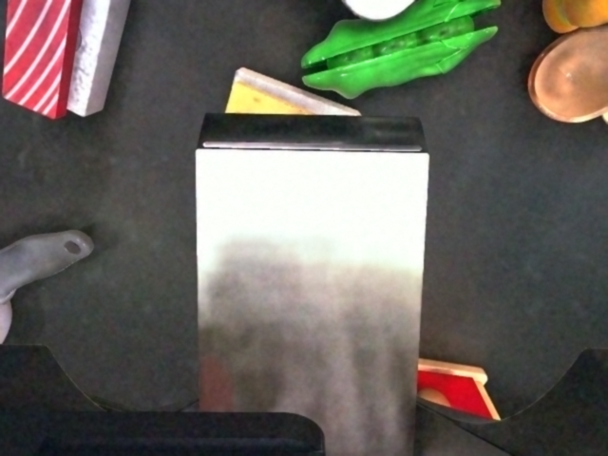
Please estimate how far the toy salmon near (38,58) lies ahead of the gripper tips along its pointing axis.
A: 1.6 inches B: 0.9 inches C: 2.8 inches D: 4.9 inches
C
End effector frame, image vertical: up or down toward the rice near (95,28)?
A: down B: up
B
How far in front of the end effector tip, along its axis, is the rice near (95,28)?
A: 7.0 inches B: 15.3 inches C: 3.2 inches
C
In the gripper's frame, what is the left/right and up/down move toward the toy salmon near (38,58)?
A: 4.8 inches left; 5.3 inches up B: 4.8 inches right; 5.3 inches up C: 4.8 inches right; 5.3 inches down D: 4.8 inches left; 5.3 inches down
A
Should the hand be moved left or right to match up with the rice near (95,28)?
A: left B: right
A
